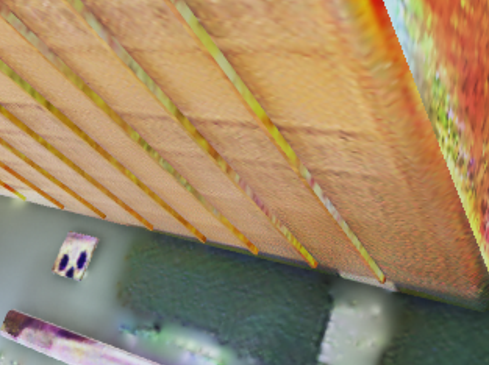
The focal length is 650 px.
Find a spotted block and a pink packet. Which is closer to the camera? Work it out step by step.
Spotted block: at (80, 256), depth ≈ 56.4 cm
Pink packet: at (100, 359), depth ≈ 49.5 cm
Depths: 49.5 < 56.4
Answer: pink packet
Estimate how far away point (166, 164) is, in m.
0.37
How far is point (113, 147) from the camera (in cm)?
38.0
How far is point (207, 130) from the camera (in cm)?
30.3
